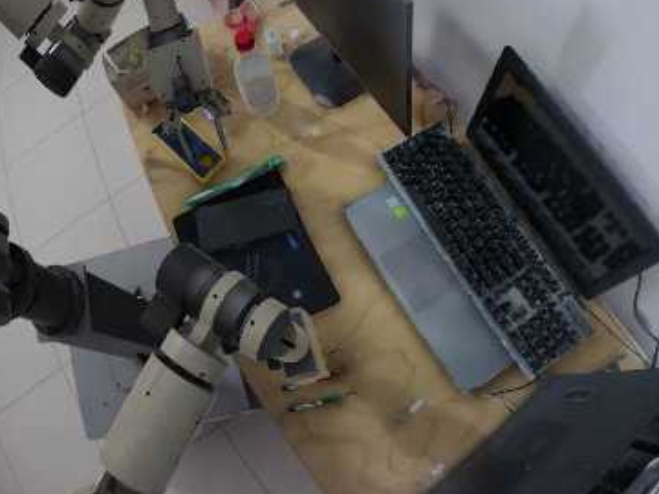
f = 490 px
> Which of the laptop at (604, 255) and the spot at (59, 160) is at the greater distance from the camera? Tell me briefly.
The spot at (59, 160) is further away.
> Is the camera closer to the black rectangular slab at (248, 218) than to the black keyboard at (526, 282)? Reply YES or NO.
NO
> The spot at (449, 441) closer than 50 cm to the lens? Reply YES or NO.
NO
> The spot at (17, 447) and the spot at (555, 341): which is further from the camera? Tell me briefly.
The spot at (17, 447) lies farther out.
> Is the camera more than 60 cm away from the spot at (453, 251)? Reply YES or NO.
YES
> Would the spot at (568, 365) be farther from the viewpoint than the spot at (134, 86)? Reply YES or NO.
NO
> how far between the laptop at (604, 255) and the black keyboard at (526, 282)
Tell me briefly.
They're about 13.9 cm apart.
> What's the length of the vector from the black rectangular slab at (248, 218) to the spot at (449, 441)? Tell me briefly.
roughly 48.0 cm
